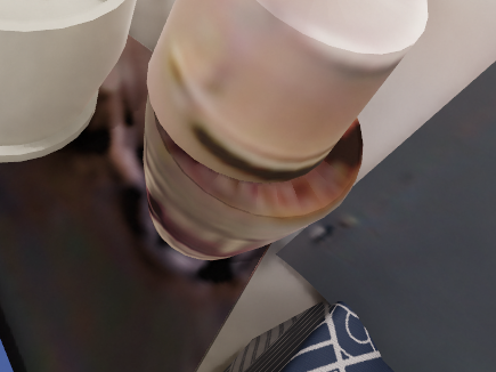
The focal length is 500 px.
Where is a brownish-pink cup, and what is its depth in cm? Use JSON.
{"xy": [214, 203], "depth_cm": 12.4}
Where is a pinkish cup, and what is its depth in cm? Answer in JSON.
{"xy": [283, 95], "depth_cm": 10.4}
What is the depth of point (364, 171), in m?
0.210
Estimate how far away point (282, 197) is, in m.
0.133
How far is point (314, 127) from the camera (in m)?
0.115
